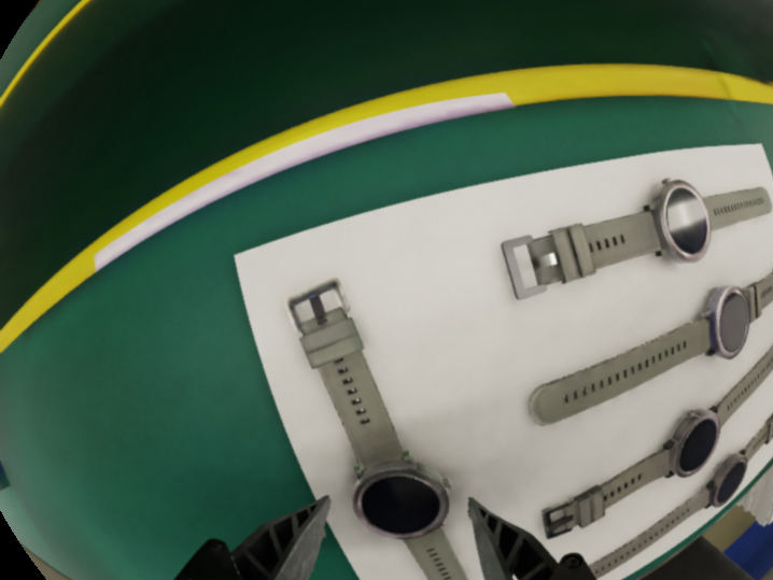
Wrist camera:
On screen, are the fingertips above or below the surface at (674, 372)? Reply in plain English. In the picture, the fingertips are below the surface at (674, 372).
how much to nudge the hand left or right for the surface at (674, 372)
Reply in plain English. From here, 16.1 cm to the right.
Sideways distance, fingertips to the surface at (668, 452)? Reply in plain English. It comes to 16.1 cm to the right.
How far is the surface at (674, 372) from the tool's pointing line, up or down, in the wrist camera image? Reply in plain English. 5.3 cm up.
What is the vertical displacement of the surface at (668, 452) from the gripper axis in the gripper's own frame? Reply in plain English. Jog 0.3 cm up.
